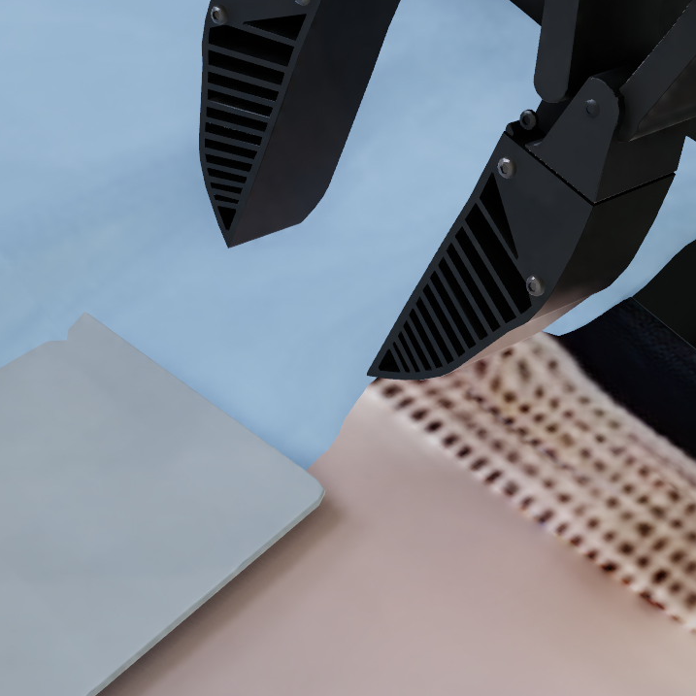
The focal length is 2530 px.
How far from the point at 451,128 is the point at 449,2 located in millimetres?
46

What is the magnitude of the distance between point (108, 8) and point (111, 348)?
10.3cm

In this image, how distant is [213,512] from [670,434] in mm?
106

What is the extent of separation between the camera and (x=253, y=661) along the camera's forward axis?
49.2 cm

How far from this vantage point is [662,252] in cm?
58.4

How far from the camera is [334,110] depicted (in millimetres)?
496

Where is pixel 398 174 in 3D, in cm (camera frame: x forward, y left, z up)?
(57.9, -1.2, 4.0)

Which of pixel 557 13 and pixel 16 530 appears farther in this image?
pixel 16 530

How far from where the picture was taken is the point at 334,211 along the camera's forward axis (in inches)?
22.39

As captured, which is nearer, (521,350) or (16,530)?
(16,530)

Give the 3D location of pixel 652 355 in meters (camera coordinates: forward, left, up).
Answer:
(0.565, -0.068, -0.002)

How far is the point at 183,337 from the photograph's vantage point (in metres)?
0.537

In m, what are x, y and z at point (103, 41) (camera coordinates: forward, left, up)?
(0.586, 0.057, 0.071)

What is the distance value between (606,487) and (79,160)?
0.136m

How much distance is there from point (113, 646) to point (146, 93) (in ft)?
0.485

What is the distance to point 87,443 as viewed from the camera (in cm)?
51.4

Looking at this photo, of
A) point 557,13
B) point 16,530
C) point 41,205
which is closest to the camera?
point 557,13

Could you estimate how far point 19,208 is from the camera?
0.544 m

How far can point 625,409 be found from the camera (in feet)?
1.803

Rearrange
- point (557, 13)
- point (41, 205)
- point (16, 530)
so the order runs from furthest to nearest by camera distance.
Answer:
point (41, 205), point (16, 530), point (557, 13)

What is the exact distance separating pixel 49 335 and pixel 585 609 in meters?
0.125

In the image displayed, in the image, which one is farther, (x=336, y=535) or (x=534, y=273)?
(x=336, y=535)

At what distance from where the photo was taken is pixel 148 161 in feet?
1.843
